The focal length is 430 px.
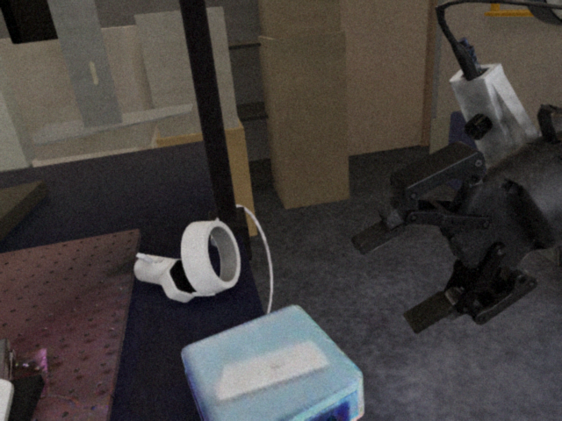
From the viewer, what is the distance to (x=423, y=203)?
0.318 metres

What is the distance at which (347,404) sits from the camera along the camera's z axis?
1.075 feet

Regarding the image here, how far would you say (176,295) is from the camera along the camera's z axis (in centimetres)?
49.2

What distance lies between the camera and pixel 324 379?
1.085ft

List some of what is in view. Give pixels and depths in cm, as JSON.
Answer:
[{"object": "white vr controller", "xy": [176, 274], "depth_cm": 49.7}]

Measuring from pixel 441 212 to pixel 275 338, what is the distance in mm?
181

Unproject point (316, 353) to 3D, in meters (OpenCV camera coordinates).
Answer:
(0.030, 0.120, 0.356)

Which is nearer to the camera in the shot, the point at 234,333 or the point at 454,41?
the point at 454,41

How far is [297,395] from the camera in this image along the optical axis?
32.0 cm

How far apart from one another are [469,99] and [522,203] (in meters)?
0.111

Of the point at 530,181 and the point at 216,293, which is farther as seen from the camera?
the point at 216,293

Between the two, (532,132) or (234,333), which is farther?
(234,333)

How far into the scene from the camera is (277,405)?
31.3 centimetres

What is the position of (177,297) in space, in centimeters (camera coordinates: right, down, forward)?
(-12.0, 10.2, 49.7)

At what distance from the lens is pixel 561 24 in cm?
33.1

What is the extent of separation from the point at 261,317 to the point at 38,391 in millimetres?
197

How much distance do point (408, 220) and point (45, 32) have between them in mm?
1386

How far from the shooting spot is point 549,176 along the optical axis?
0.285 metres
